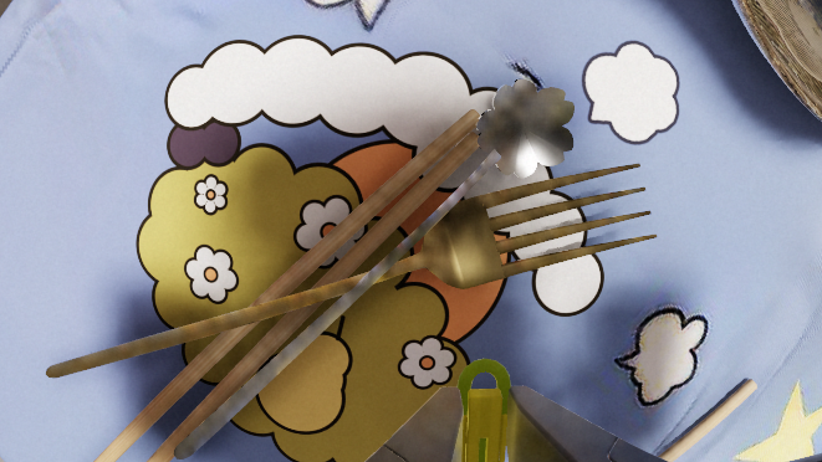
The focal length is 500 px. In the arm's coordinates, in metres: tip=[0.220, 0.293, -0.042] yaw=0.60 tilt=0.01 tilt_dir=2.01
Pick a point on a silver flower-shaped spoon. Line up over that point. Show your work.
Silver flower-shaped spoon: pixel (539, 138)
Going straight down, the gripper lands at: (463, 334)
Offset right in the picture: about 0.021 m
Offset up in the picture: about 0.059 m
Picture right, in the arm's axes = (cos(yaw), sin(yaw)) = (cos(0.60), sin(0.60)) = (0.825, 0.565)
Picture up, in the arm's axes = (-sin(yaw), cos(yaw)) = (-0.565, 0.825)
Move = offset right * picture right + offset up * picture up = 0.021 * (0.825, 0.565) + 0.059 * (-0.565, 0.825) = (-0.016, 0.061) m
New position = tip + move = (0.220, 0.293) + (-0.016, 0.061) = (0.204, 0.354) m
Length of the move = sqrt((-0.016)^2 + 0.061^2) = 0.063 m
Lined up before the move (within 0.02 m)? 0.063 >= 0.02, so no
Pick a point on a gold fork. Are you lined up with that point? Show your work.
Gold fork: pixel (454, 239)
Going straight down, the gripper lands at: (463, 334)
Offset right in the picture: about -0.004 m
Offset up in the picture: about 0.030 m
Picture right, in the arm's axes = (cos(yaw), sin(yaw)) = (cos(0.60), sin(0.60)) = (0.825, 0.565)
Picture up, in the arm's axes = (-sin(yaw), cos(yaw)) = (-0.565, 0.825)
Move = offset right * picture right + offset up * picture up = -0.004 * (0.825, 0.565) + 0.030 * (-0.565, 0.825) = (-0.020, 0.022) m
New position = tip + move = (0.220, 0.293) + (-0.020, 0.022) = (0.200, 0.315) m
Length of the move = sqrt((-0.020)^2 + 0.022^2) = 0.030 m
Lined up (within 0.02 m)? 0.030 >= 0.02, so no
